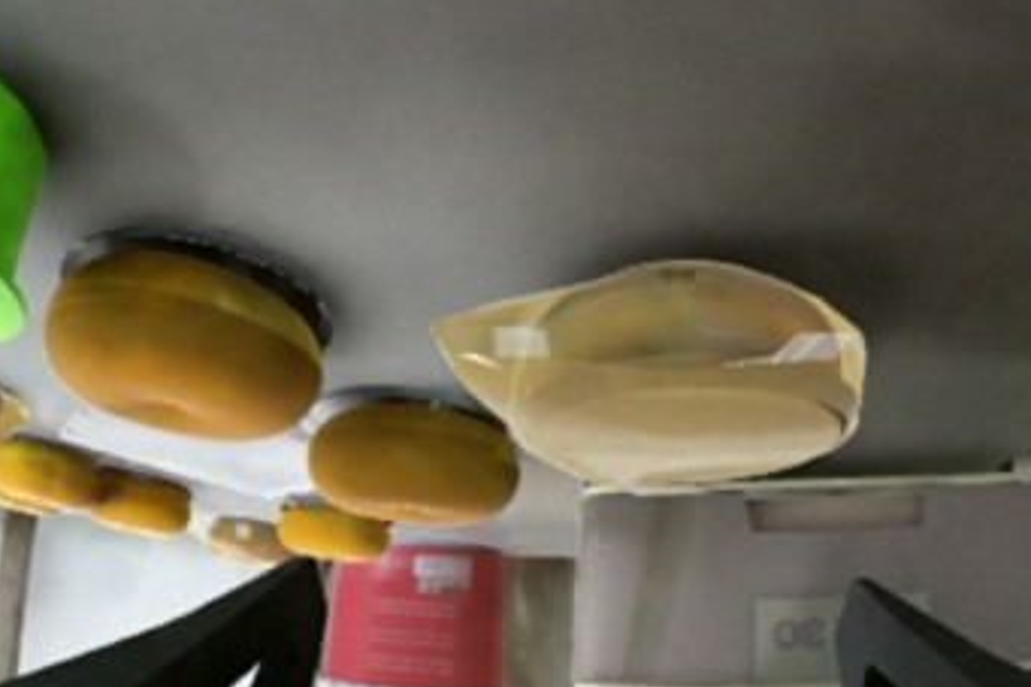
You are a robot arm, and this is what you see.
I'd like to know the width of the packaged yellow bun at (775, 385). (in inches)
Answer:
3
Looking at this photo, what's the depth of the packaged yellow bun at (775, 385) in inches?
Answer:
6
